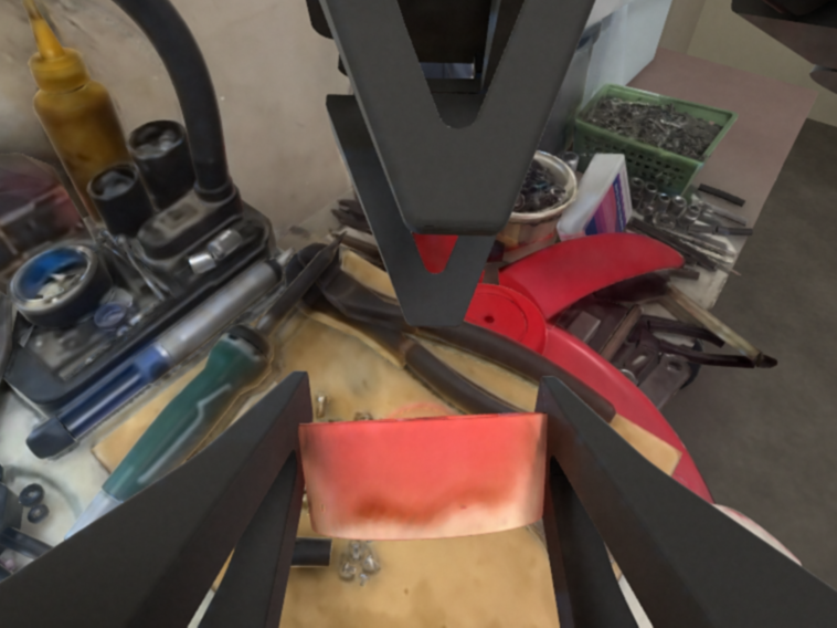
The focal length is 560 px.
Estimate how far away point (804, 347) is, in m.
1.194
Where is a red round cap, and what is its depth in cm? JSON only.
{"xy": [404, 457], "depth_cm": 8.4}
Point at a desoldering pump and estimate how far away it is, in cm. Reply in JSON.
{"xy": [116, 389], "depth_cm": 30.6}
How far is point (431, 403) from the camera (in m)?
0.311
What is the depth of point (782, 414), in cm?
108.4
